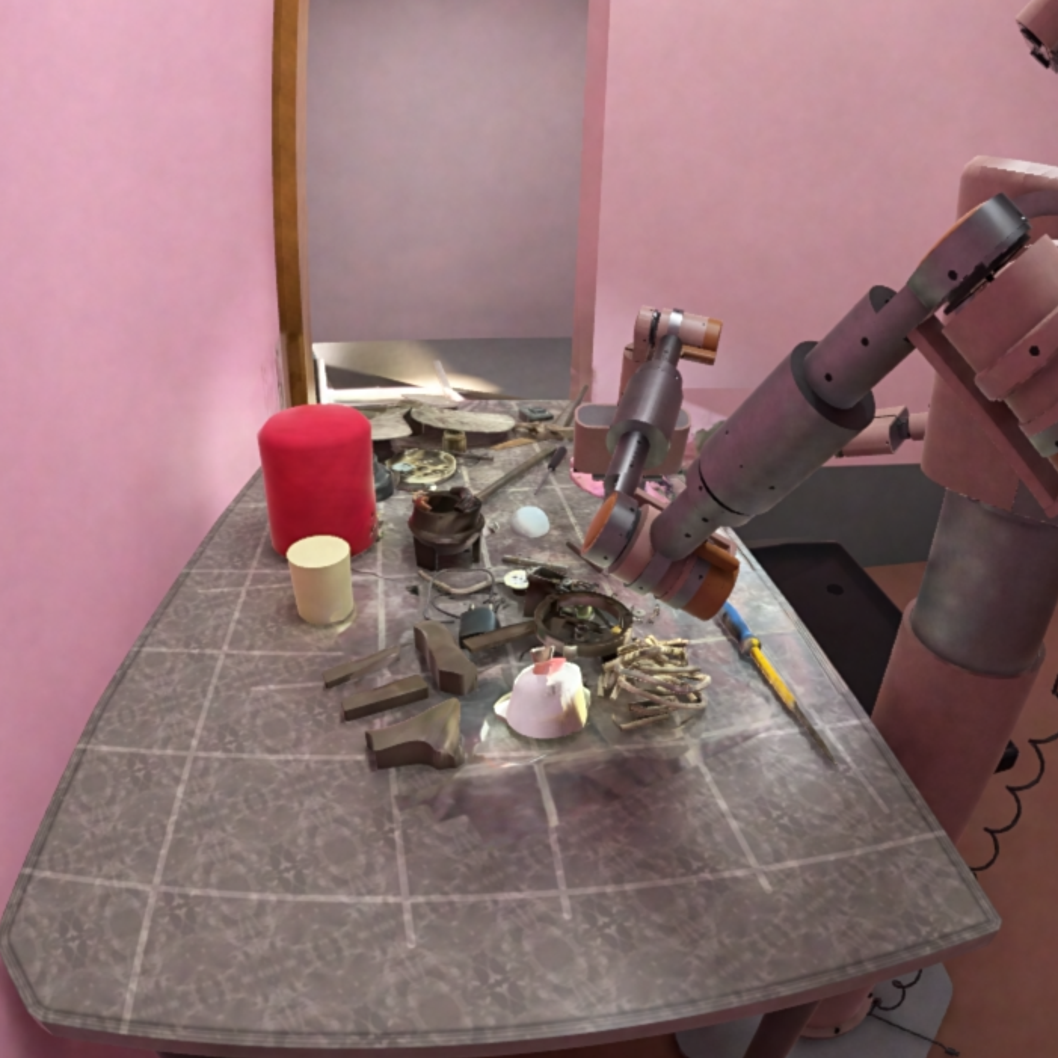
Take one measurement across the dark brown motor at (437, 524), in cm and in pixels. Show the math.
Real size ≈ 9.8 cm
Edges: (410, 530), (482, 516)
Size in pixels = √((482 − 410)² + (530 − 516)²) = 73 px
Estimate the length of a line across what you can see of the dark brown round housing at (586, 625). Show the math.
Real size ≈ 10.8 cm
Edges: (534, 621), (632, 630)
Size in pixels = √((632 − 534)² + (630 − 621)²) = 98 px
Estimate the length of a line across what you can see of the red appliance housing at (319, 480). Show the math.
Real size ≈ 15.2 cm
Edges: (264, 485), (374, 477)
Size in pixels = √((374 − 264)² + (485 − 477)²) = 110 px
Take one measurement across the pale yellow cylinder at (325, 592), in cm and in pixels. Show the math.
Real size ≈ 10.6 cm
Edges: (315, 537), (332, 623)
Size in pixels = √((332 − 315)² + (623 − 537)²) = 88 px
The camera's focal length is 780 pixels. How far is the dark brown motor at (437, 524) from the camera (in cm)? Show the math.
Depth = focal length × real size / size in pixels = 780 × 9.8 / 73 = 104.7 cm
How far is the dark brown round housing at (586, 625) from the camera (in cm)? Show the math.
Depth = focal length × real size / size in pixels = 780 × 10.8 / 98 = 86.0 cm
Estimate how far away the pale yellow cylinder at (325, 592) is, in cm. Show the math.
Depth = focal length × real size / size in pixels = 780 × 10.6 / 88 = 94.0 cm
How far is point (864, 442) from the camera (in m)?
1.160
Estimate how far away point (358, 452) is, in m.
0.996
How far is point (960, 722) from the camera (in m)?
0.751
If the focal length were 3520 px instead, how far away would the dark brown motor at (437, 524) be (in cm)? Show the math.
Depth = focal length × real size / size in pixels = 3520 × 9.8 / 73 = 472.5 cm
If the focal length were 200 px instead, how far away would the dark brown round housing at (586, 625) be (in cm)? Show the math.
Depth = focal length × real size / size in pixels = 200 × 10.8 / 98 = 22.0 cm
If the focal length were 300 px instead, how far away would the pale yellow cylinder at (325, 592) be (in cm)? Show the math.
Depth = focal length × real size / size in pixels = 300 × 10.6 / 88 = 36.1 cm
